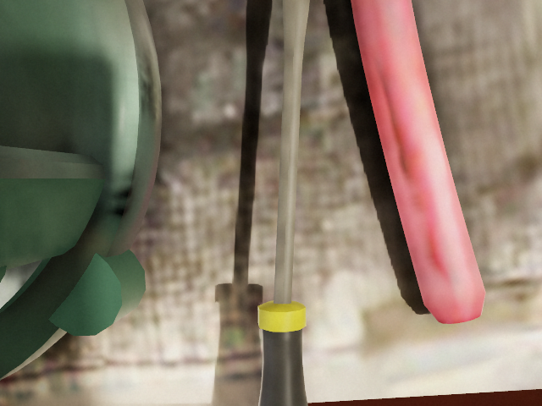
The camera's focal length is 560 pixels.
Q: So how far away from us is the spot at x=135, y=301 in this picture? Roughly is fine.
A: Close to 4 in.
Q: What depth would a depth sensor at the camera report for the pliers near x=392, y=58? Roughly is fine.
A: Somewhere near 4 in.
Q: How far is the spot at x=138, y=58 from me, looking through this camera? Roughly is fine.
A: Maybe 4 in.
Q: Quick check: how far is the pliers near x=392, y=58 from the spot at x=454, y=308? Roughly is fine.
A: Best guess: 2 in.
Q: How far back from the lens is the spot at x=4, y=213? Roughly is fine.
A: About 3 in from the camera.
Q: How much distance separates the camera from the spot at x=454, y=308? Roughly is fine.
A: It's 4 in away.
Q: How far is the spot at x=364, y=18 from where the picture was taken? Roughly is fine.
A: That's 4 in.
